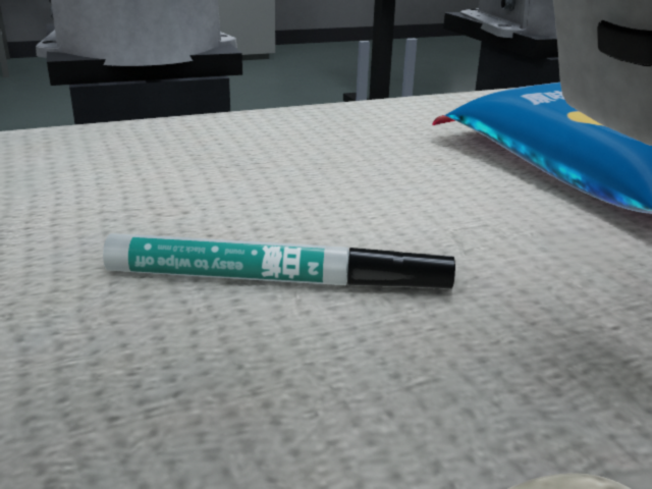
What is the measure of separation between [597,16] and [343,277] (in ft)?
0.445

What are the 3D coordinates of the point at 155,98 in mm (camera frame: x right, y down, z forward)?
(-154, -132, 607)

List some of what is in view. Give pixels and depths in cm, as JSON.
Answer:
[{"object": "black marker cap", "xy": [398, 274], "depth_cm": 27.5}]

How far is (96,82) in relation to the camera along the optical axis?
59.2 cm

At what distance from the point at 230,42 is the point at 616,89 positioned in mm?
524

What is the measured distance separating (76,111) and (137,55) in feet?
0.237

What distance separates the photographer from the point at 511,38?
0.773 metres

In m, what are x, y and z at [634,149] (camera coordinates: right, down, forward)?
(0.161, -0.050, 0.351)

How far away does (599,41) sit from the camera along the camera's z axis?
193 millimetres

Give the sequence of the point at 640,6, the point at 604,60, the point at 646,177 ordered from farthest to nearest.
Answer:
1. the point at 646,177
2. the point at 604,60
3. the point at 640,6

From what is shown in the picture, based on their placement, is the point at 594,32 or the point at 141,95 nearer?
the point at 594,32

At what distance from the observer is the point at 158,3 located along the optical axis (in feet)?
1.913

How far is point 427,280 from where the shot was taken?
276 mm

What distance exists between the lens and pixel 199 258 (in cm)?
27.9

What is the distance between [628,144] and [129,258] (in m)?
0.260

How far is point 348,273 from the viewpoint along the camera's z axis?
276 millimetres

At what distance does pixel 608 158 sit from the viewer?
0.353 metres

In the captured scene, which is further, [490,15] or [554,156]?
[490,15]
